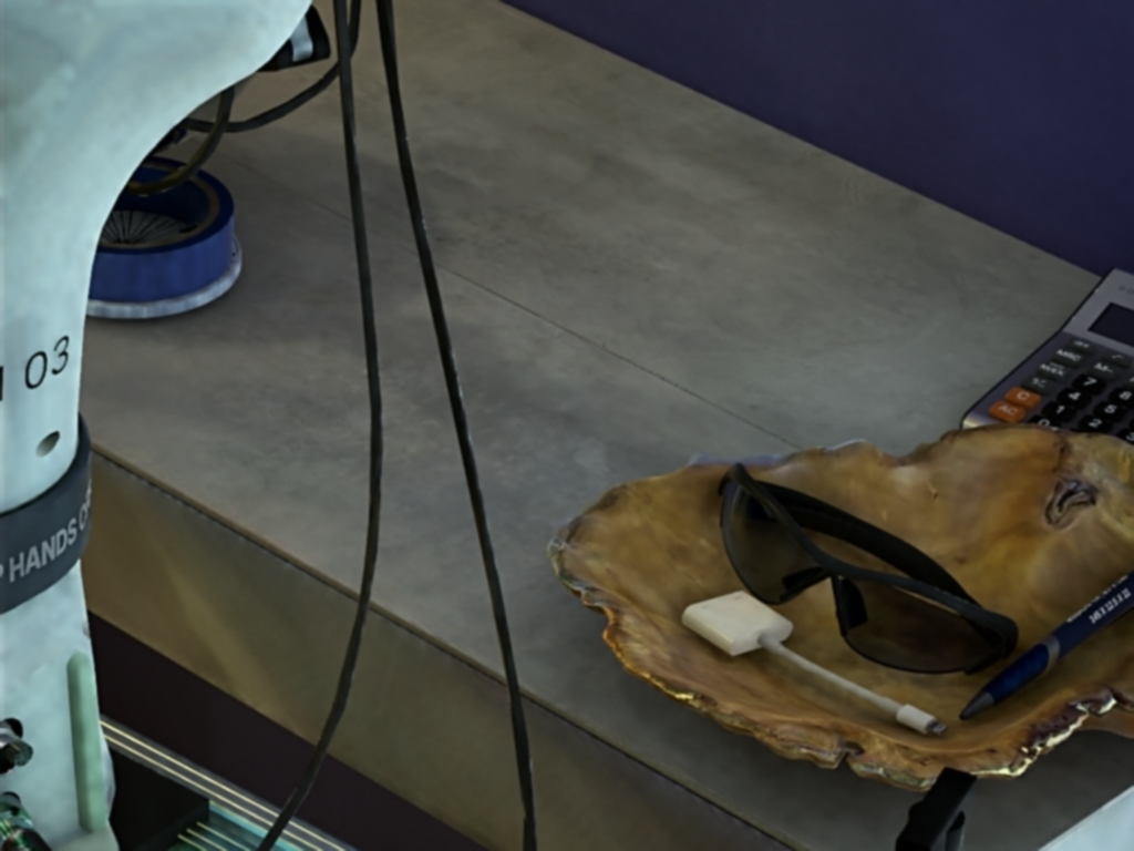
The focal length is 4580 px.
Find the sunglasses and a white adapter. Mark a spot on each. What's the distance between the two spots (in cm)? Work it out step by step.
Sunglasses: pixel (759, 555), depth: about 180.2 cm
White adapter: pixel (756, 625), depth: about 178.7 cm
Offset in the image plane: about 2.7 cm
Depth offset = 180.2 - 178.7 = 1.5 cm
Distance = sqrt(offset in the image plane^2 + depth offset^2) = sqrt(2.7^2 + 1.5^2) = 3.1 cm
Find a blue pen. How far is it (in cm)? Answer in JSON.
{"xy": [1063, 642], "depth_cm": 179.0}
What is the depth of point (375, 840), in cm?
266.0
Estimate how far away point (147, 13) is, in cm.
138.9
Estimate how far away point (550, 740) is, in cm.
178.8
